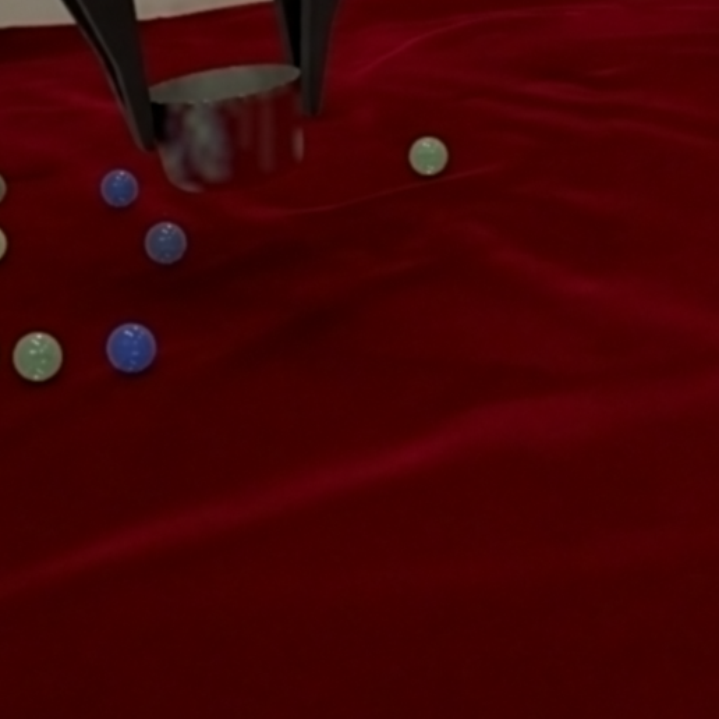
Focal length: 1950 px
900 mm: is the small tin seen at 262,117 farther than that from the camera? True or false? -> false
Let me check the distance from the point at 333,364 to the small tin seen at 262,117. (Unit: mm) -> 109
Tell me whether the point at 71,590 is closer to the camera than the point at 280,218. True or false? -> true
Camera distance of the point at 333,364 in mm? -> 542
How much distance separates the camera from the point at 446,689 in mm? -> 363
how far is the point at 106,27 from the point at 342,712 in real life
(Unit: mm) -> 294
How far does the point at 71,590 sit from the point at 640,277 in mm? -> 217
